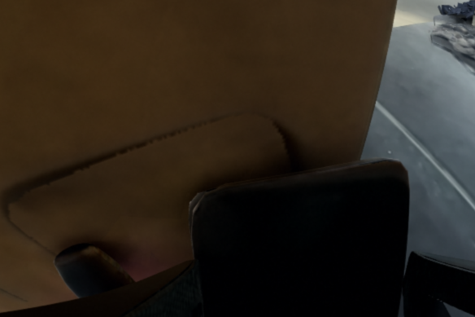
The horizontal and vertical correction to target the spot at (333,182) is 0.8 centimeters right and 2.4 centimeters up.
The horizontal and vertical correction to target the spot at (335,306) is 1.1 centimeters right and 1.7 centimeters down.
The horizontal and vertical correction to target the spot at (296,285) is 0.2 centimeters left and 0.6 centimeters down.
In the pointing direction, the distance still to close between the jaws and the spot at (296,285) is 0.7 centimeters.
